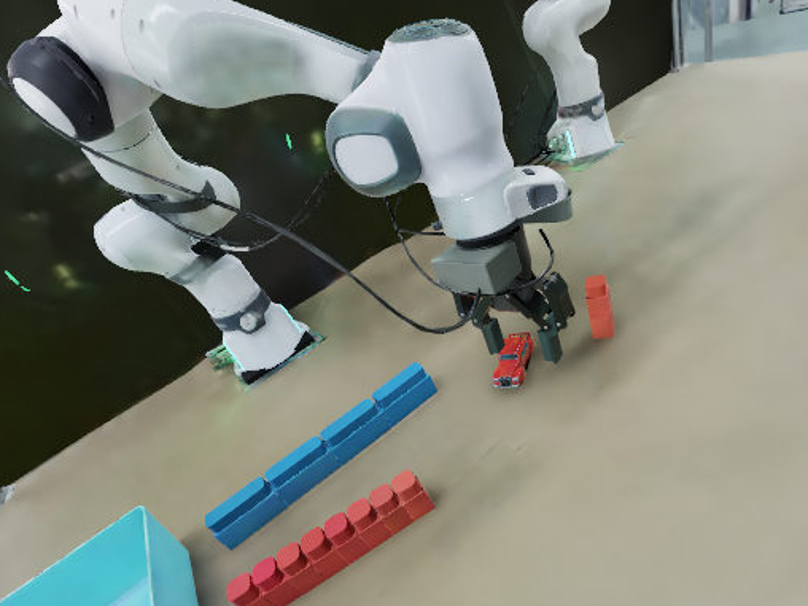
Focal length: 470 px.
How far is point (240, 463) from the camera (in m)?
0.828
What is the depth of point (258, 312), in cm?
98.0
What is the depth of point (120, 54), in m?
0.479
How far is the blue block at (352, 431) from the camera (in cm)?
70.5
